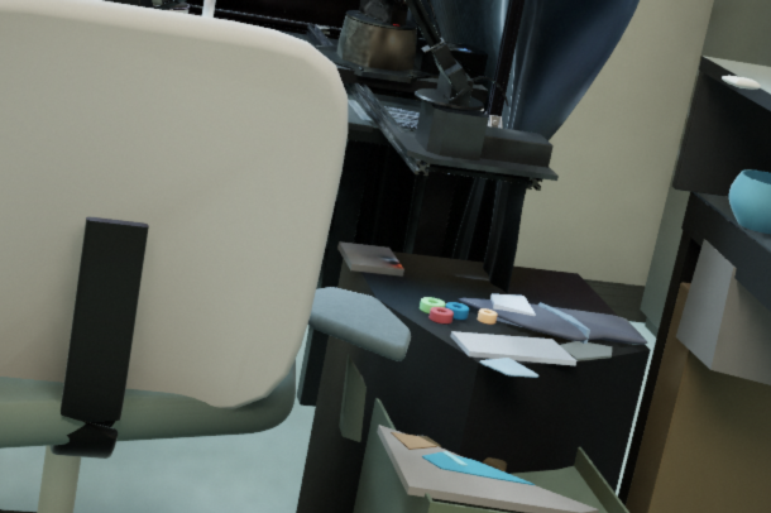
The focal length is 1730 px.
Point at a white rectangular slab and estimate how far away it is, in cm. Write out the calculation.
Position in the image: (537, 346)
Opposite edges: (456, 343), (568, 352)
Span in pixels = sqrt((568 - 456)^2 + (352 - 343)^2) = 112 px
True span ≈ 16.7 cm
Distance = focal length * true span / span in pixels = 1730 * 16.7 / 112 = 258.0 cm
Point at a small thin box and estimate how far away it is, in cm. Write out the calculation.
Position in the image: (358, 254)
Opposite edges: (342, 255), (399, 262)
Span in pixels = sqrt((399 - 342)^2 + (262 - 255)^2) = 57 px
True span ≈ 9.0 cm
Distance = focal length * true span / span in pixels = 1730 * 9.0 / 57 = 273.2 cm
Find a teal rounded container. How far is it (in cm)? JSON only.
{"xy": [770, 207], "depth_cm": 250.1}
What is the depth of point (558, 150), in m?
4.430
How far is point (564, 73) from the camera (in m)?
2.643
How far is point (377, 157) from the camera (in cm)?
353.9
